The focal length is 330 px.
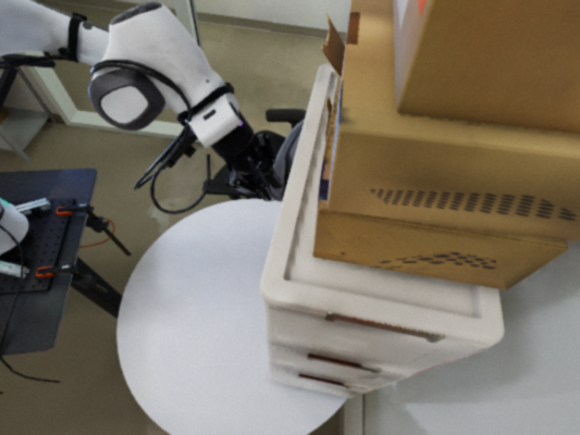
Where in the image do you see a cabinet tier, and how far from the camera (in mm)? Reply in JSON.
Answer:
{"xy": [398, 355], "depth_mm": 496}

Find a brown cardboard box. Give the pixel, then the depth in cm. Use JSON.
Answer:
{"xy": [522, 194], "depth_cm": 26.8}

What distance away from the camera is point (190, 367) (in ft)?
3.58

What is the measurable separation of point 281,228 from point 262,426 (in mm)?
851

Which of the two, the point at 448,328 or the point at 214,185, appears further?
the point at 214,185

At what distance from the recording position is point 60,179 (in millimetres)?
1135

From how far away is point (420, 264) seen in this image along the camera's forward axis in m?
0.39

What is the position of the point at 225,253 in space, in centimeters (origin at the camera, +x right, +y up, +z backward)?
(-25.0, -14.4, -131.4)

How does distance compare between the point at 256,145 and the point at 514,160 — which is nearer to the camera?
the point at 514,160

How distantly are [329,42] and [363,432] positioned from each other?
1246 mm

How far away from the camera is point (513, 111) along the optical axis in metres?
0.23

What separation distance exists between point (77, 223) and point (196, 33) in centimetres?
137.5

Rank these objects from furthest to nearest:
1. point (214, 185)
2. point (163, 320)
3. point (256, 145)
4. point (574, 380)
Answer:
point (214, 185) > point (163, 320) > point (256, 145) > point (574, 380)

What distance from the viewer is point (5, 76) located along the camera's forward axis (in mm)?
1121

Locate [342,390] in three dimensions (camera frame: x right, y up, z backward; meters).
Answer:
(0.153, -0.504, -0.955)

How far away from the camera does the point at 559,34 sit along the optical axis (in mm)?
189

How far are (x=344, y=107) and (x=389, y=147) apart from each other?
4.8 centimetres

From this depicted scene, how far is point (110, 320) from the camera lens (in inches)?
73.17

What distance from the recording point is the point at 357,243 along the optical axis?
373 millimetres
